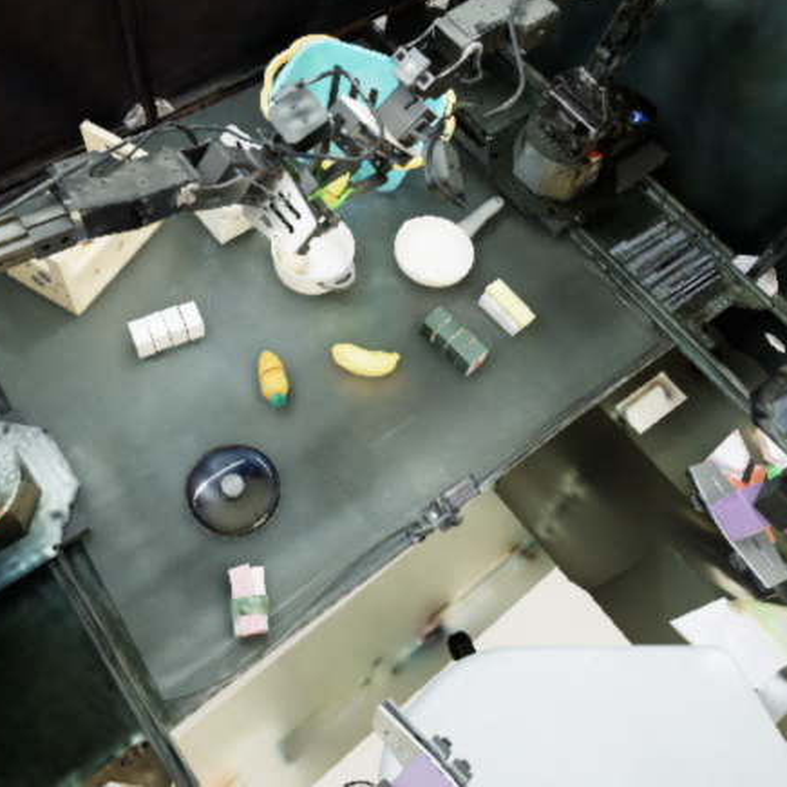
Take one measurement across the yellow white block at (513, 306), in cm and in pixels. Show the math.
True size: about 7.6 cm
Edges: (490, 284), (528, 321)
Size in the image = sqrt((528 - 490)^2 + (321 - 284)^2) = 53 px
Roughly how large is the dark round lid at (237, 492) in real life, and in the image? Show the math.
True size: about 11.6 cm
Edges: (184, 492), (279, 492)
Size in the image = 279 - 184 = 95 px
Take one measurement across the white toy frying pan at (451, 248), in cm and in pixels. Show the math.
True size: about 9.5 cm
Edges: (446, 219), (461, 278)
Size in the image = sqrt((461 - 446)^2 + (278 - 219)^2) = 61 px
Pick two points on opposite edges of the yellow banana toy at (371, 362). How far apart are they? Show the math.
True size: about 8.3 cm
Edges: (333, 355), (394, 367)
Size in the image = sqrt((394 - 333)^2 + (367 - 355)^2) = 62 px
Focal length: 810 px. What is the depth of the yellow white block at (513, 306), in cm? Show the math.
Distance from the camera = focal length * true size / size in the image = 810 * 7.6 / 53 = 116.2 cm
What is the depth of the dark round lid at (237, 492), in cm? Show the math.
Distance from the camera = focal length * true size / size in the image = 810 * 11.6 / 95 = 98.9 cm
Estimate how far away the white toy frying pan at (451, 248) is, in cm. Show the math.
Distance from the camera = focal length * true size / size in the image = 810 * 9.5 / 61 = 126.1 cm
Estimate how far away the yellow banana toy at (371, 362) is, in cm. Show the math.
Distance from the camera = focal length * true size / size in the image = 810 * 8.3 / 62 = 108.4 cm
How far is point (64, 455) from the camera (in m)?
1.008
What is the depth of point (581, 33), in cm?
133.0
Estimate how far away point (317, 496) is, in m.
1.011
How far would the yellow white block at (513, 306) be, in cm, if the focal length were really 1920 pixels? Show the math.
Distance from the camera = focal length * true size / size in the image = 1920 * 7.6 / 53 = 275.3 cm
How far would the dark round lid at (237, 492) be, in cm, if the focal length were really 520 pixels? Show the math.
Distance from the camera = focal length * true size / size in the image = 520 * 11.6 / 95 = 63.5 cm
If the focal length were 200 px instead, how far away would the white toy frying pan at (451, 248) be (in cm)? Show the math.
Distance from the camera = focal length * true size / size in the image = 200 * 9.5 / 61 = 31.1 cm
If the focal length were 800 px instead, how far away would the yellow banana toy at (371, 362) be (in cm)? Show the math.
Distance from the camera = focal length * true size / size in the image = 800 * 8.3 / 62 = 107.1 cm
